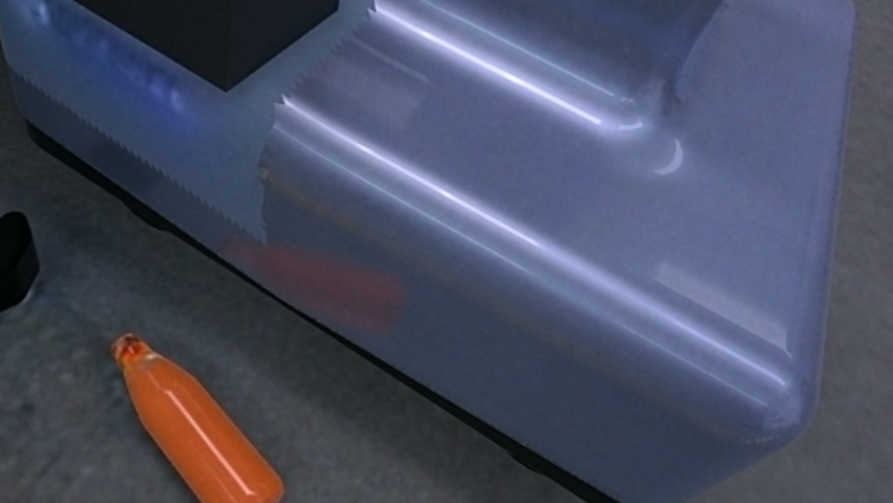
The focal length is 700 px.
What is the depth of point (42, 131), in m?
0.661
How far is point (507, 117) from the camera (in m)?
0.522
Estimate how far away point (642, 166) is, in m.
0.518
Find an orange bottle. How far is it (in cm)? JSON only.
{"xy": [241, 472], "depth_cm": 57.3}
